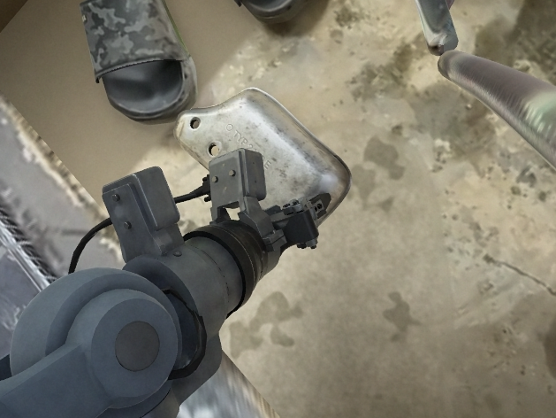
**Question:** How far does the grey camo slide sandal @ (148, 87) lie from the point of view of this shot?
Options: 64.8 centimetres | 122.0 centimetres
**Answer:** 64.8 centimetres

**Question:** depth check: the spot at (106, 384) beyond the spot at (136, 174)?
Options: No | Yes
**Answer:** No

**Question:** Give me the range from the camera to the spot at (247, 191).
Options: 68.2 centimetres | 44.7 centimetres
**Answer:** 44.7 centimetres

